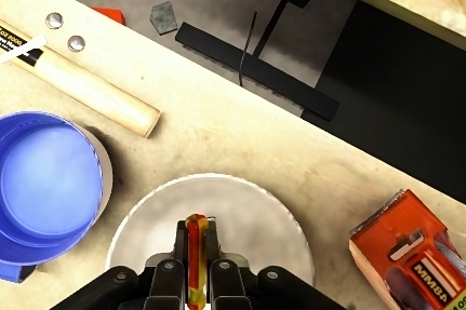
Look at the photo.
how much to move the arm left or right and up or down so it lines up with the orange red tape dispenser
(A) right by 15.1 centimetres / up by 3.7 centimetres
(B) left by 15.1 centimetres / down by 3.7 centimetres
(C) left by 15.1 centimetres / up by 3.7 centimetres
(D) right by 15.1 centimetres / down by 3.7 centimetres

D

What lateral offset do the fingertips have to make up to be aligned with the blue round container at (35, 169)?
(A) left by 13.7 centimetres
(B) right by 13.7 centimetres

A

Is the white zip tie further left than the gripper is?
(A) No
(B) Yes

B

how much further forward from fingertips to the white zip tie
(A) 3.1 centimetres
(B) 6.5 centimetres
(C) 1.5 centimetres
(D) 0.7 centimetres

B

Looking at the wrist feed, should the fingers be moved up or down to point at the white zip tie?
(A) down
(B) up

B

how far forward along the gripper's axis is the orange red tape dispenser relative to the finger tips
(A) 2.9 centimetres
(B) 5.1 centimetres

A

How far must you still advance to be level with the blue round container at (35, 169)?
(A) 2.3 centimetres
(B) 19.8 centimetres
(C) 4.7 centimetres
(D) 9.7 centimetres

D

